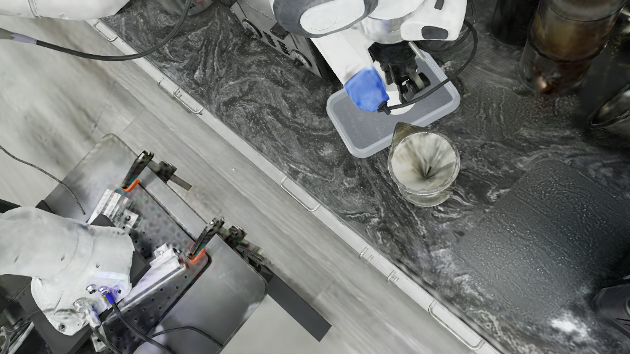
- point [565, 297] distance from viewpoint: 65.7 cm
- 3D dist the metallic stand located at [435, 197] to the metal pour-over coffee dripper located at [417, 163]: 6.5 cm
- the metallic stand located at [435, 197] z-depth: 75.3 cm
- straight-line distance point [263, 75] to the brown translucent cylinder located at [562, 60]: 54.5 cm
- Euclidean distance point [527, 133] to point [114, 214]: 84.1 cm
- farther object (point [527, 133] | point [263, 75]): point [263, 75]
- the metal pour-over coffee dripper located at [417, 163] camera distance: 74.9 cm
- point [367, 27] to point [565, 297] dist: 48.4 cm
